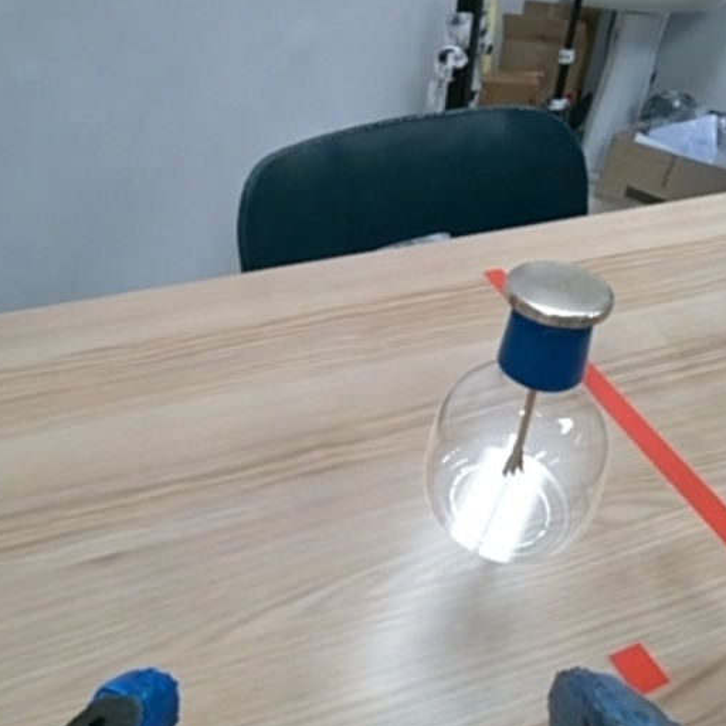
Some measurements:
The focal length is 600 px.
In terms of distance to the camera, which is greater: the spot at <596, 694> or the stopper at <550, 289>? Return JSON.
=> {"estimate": "stopper at <550, 289>"}
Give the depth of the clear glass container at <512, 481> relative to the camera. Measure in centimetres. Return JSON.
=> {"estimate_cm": 29.8}
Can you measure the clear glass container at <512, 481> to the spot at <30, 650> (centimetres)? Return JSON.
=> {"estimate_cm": 25.0}
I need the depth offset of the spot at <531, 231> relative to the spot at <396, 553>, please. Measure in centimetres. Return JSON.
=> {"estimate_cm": 27.1}
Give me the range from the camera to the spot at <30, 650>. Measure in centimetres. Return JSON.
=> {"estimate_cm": 30.2}
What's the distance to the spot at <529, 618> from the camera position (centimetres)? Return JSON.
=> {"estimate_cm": 32.7}
